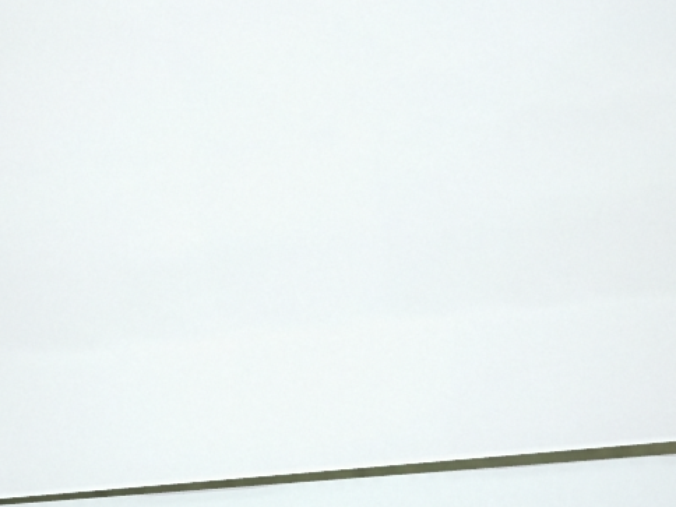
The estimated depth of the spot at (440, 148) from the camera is forty-one centimetres.
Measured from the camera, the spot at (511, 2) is thirty-eight centimetres away.
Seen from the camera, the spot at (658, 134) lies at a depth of forty-one centimetres.
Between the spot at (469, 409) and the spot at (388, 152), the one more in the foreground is the spot at (388, 152).
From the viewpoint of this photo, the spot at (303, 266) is forty-four centimetres away.
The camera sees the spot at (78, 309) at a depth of forty-five centimetres.
